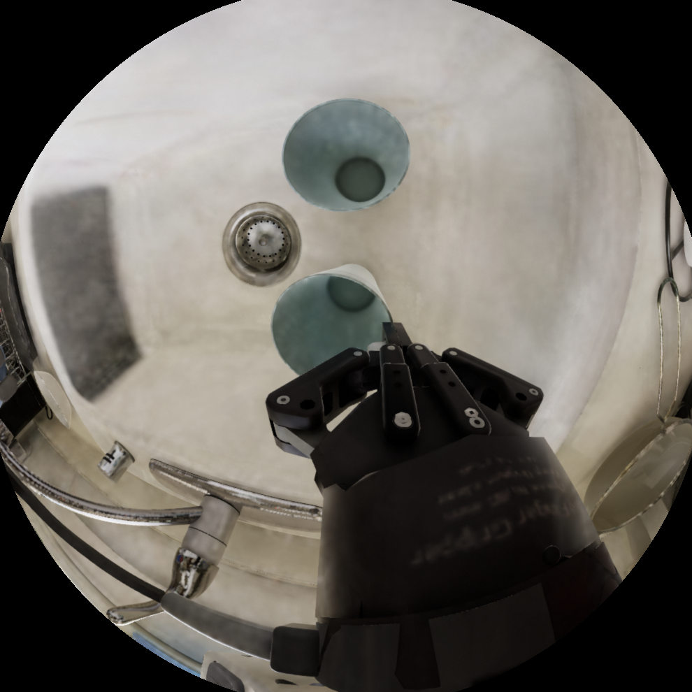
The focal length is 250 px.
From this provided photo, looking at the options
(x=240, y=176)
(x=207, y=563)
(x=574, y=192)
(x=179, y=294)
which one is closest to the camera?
(x=574, y=192)

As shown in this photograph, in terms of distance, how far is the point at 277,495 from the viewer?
20.7cm

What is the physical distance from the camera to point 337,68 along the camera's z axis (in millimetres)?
122

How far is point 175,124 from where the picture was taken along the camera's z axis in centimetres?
16.3

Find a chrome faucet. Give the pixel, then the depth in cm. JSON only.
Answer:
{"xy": [305, 517], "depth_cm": 19.9}

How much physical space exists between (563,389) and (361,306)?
0.732 feet

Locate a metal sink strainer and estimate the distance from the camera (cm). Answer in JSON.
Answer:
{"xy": [264, 235], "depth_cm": 31.5}

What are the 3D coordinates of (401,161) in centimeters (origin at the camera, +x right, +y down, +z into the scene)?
(4.2, -13.9, 15.0)

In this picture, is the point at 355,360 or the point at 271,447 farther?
the point at 271,447

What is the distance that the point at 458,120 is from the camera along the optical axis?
0.534 feet

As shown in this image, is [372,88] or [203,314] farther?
[203,314]

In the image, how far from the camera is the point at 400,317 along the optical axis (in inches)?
12.36

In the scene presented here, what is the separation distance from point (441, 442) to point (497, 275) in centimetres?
15.6

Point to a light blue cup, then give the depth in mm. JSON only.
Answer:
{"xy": [353, 148], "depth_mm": 198}

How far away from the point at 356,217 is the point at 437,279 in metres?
0.119

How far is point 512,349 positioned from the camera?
15.2cm

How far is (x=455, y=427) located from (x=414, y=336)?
9.76 inches

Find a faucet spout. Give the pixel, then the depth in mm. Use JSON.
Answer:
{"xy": [187, 517], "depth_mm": 170}

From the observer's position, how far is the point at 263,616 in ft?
0.577

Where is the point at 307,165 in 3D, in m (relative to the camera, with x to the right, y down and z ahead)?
(-0.033, -0.154, 0.173)

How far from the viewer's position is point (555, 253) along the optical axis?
0.329ft
